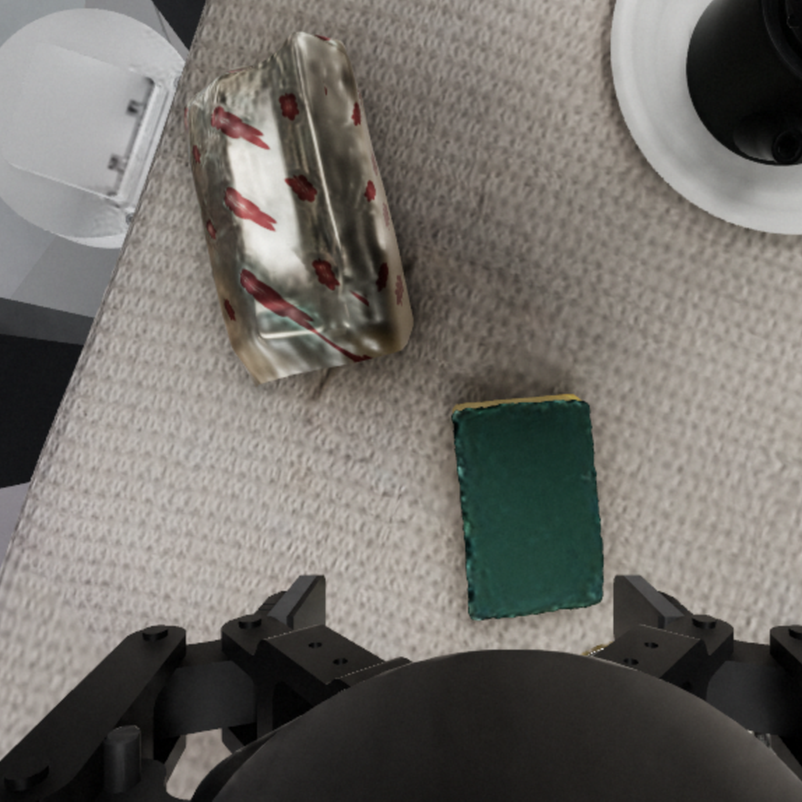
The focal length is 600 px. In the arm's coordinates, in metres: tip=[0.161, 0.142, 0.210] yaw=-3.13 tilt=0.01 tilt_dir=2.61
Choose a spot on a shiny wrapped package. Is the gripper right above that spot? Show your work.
Shiny wrapped package: pixel (287, 147)
Going straight down, the gripper lands at: (457, 520)
Gap right in the image ≈ -0.074 m
Gap up in the image ≈ 0.170 m
Image right, in the arm's axes = (cos(yaw), sin(yaw)) = (cos(-3.13), sin(-3.13)) = (-1.000, -0.012)
Image up, in the arm's axes = (-sin(yaw), cos(yaw)) = (0.012, -1.000)
Move = gap right * image right + gap up * image up = -0.074 * (-1.000, -0.012) + 0.170 * (0.012, -1.000) = (0.076, -0.169) m
Target = tip + move = (0.161, 0.142) + (0.076, -0.169) = (0.237, -0.027) m
Distance to move = sqrt(0.076^2 + (-0.169)^2) = 0.185 m
Lined up (within 0.02 m)? 0.185 >= 0.02, so no
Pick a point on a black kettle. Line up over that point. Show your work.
Black kettle: pixel (731, 67)
Going straight down, the gripper lands at: (457, 520)
Gap right in the image ≈ 0.119 m
Gap up in the image ≈ 0.207 m
Image right, in the arm's axes = (cos(yaw), sin(yaw)) = (cos(-3.13), sin(-3.13)) = (-1.000, -0.012)
Image up, in the arm's axes = (-sin(yaw), cos(yaw)) = (0.012, -1.000)
Move = gap right * image right + gap up * image up = 0.119 * (-1.000, -0.012) + 0.207 * (0.012, -1.000) = (-0.117, -0.208) m
Target = tip + move = (0.161, 0.142) + (-0.117, -0.208) = (0.044, -0.066) m
Distance to move = sqrt((-0.117)^2 + (-0.208)^2) = 0.239 m
Lined up to begin with (within 0.02 m)? 0.239 >= 0.02, so no
